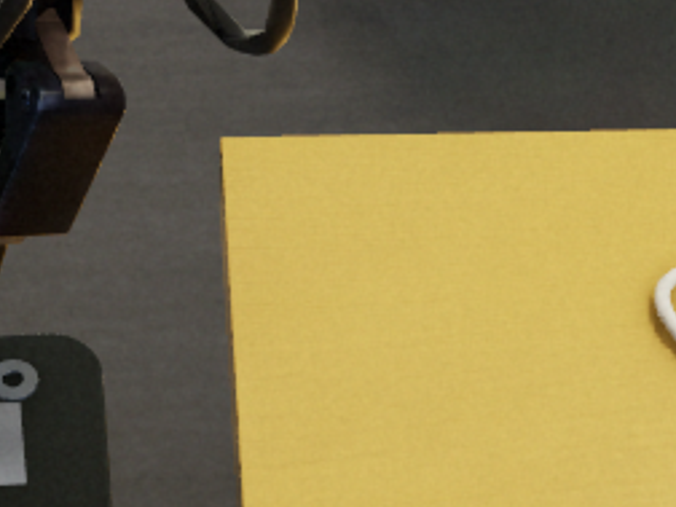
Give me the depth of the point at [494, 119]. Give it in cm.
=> ~233.4 centimeters
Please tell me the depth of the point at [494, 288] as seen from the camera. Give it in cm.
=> ~82.3 centimeters
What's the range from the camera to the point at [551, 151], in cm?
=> ~88.2 centimeters
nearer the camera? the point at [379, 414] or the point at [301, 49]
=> the point at [379, 414]
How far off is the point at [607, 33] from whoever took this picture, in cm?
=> ~245.4 centimeters
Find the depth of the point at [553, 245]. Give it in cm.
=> ~84.2 centimeters
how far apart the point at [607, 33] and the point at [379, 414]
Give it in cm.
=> ~174.7 centimeters
